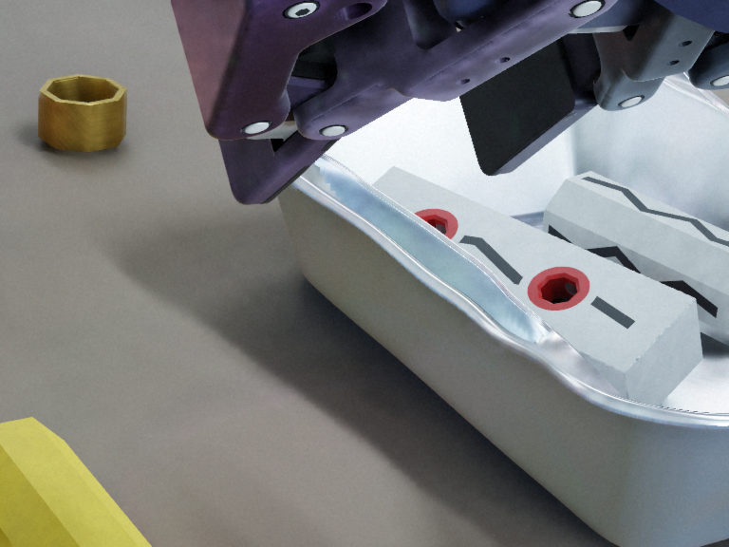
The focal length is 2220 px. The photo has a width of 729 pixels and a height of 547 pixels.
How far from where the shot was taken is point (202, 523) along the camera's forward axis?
507 millimetres

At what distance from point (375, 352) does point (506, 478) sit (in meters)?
0.069

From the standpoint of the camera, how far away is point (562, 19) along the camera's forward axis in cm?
34.9

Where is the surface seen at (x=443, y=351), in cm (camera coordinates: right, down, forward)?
(2.0, 1.9, 55.1)

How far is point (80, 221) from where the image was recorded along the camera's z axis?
653 mm

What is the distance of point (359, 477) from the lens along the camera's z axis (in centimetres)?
53.1

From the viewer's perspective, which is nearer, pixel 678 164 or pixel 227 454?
pixel 227 454

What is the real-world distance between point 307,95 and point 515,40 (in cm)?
4.4

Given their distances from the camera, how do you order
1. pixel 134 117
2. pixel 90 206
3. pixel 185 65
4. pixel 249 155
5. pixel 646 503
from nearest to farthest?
pixel 249 155
pixel 646 503
pixel 90 206
pixel 134 117
pixel 185 65

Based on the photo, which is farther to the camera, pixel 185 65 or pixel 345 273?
pixel 185 65

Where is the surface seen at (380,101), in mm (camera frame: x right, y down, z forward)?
(3, -29, 375)

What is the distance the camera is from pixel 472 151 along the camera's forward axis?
65.9 cm

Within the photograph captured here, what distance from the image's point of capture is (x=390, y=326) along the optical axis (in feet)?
1.888

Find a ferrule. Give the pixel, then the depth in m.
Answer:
(101, 112), 0.694 m

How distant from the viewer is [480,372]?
1.761ft

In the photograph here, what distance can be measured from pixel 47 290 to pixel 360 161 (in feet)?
0.324

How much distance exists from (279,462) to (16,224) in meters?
0.151

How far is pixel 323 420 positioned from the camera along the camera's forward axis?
555mm
